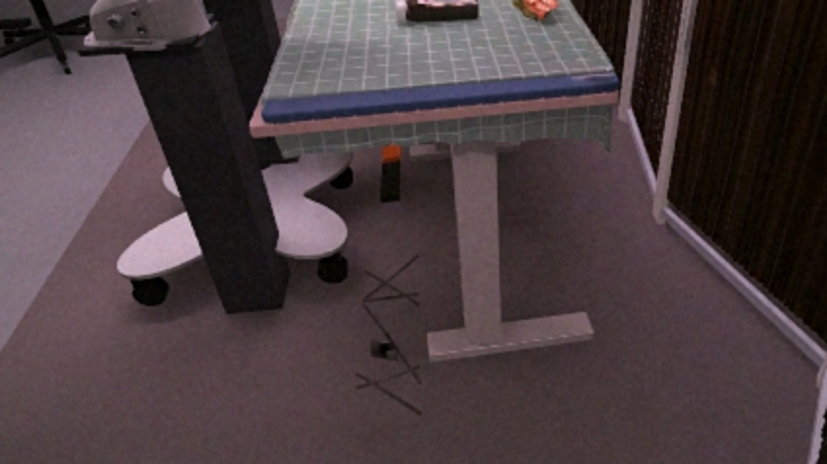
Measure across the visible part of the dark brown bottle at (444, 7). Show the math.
Actual size ≈ 14.1 cm
Opposite edges: (406, 10), (477, 6)
Size in pixels = √((477 - 406)² + (10 - 6)²) = 71 px
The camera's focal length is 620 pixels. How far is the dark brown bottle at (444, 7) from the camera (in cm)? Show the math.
Distance = focal length · actual size / size in pixels = 620 · 14.1 / 71 = 123.1 cm
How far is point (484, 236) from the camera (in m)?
1.251
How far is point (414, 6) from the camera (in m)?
1.213
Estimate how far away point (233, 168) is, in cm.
133.3
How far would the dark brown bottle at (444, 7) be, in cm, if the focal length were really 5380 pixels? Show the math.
Distance = focal length · actual size / size in pixels = 5380 · 14.1 / 71 = 1068.4 cm
